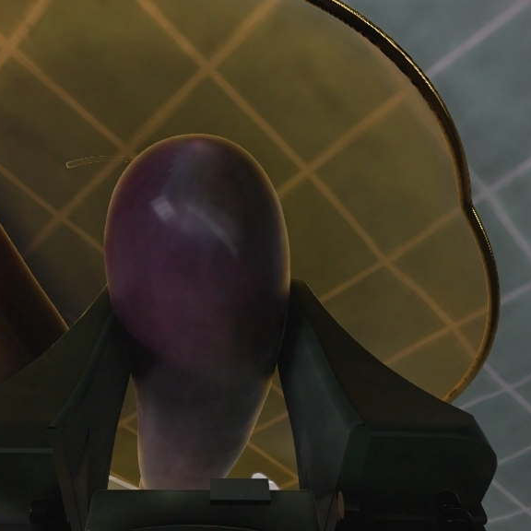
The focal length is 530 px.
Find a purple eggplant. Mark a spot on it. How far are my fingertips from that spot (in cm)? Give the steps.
Where the fingertips would meet: at (202, 307), depth ≈ 15.2 cm
Purple eggplant: at (209, 344), depth ≈ 11.4 cm
Ahead = object depth - fingertip depth = 11.4 - 15.2 = -3.8 cm
Right of the fingertips ≈ 0.2 cm
Down from the fingertips ≈ 0.5 cm
Distance = √(ahead² + right² + down²) = √((-3.8)² + 0.2² + 0.5²) = 3.8 cm
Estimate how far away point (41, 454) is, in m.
0.08
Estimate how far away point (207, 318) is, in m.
0.11
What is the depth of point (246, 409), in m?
0.14
